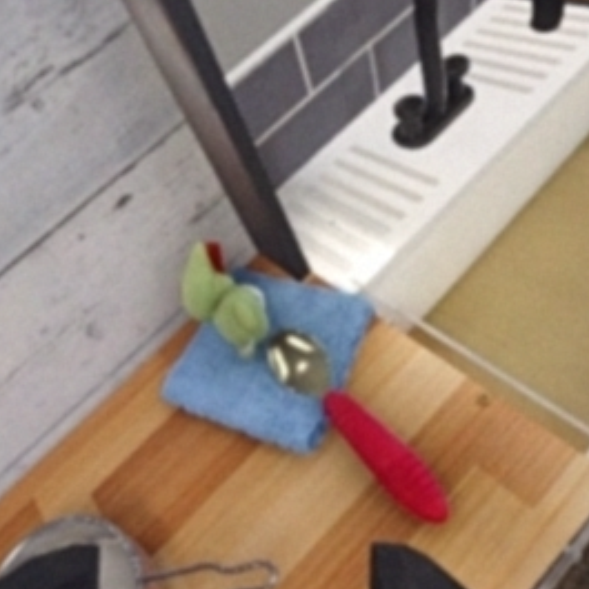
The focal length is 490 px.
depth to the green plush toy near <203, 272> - 28.1 cm
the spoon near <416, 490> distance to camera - 23.0 cm
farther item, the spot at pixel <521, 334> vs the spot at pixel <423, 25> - the spot at pixel <521, 334>
